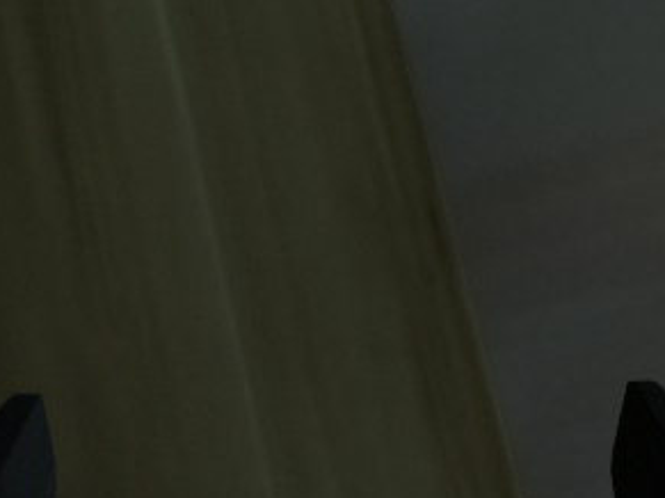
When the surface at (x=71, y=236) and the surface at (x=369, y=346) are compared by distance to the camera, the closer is the surface at (x=71, y=236).
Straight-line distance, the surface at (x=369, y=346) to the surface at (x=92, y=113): 124mm.
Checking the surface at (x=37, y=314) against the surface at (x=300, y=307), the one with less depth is the surface at (x=37, y=314).
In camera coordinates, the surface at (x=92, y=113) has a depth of 339mm.
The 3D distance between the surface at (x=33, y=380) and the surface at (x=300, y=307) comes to 105mm.
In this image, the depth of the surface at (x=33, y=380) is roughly 299mm.
